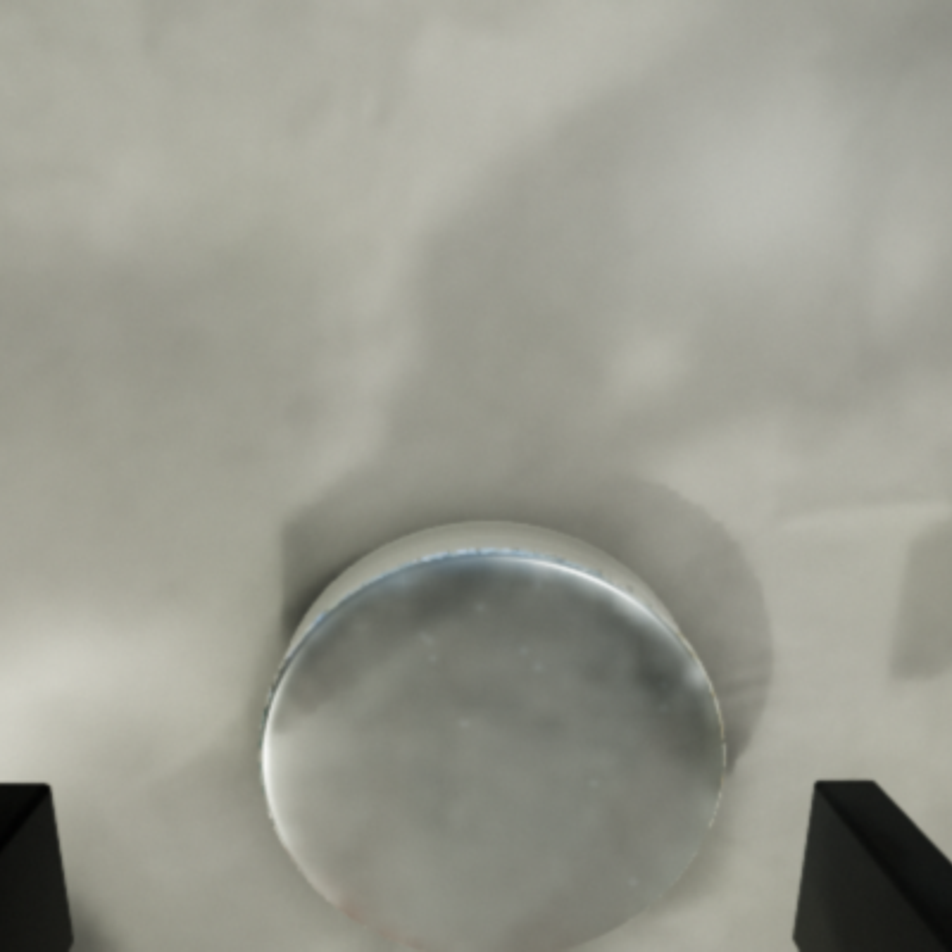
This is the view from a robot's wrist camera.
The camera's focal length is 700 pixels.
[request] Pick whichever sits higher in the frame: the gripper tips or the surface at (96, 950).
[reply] The gripper tips
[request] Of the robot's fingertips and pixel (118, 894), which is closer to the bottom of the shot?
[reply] Pixel (118, 894)
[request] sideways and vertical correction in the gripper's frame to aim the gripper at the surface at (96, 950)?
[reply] Left: 5.9 centimetres; down: 4.7 centimetres
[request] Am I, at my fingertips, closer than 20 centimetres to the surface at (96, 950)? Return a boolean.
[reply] True
